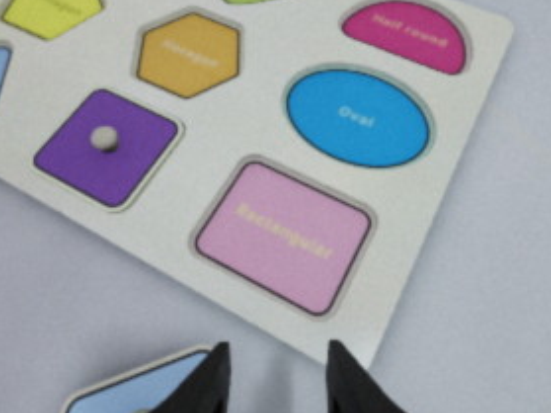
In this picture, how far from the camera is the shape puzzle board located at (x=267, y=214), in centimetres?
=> 18.0 centimetres.
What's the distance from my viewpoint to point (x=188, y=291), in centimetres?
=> 16.6 centimetres.
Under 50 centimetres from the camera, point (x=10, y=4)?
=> Yes.
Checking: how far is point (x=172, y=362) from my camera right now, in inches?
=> 5.9 inches.
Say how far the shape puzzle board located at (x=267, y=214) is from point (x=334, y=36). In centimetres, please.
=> 12.2 centimetres.
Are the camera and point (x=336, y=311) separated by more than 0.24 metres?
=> No.
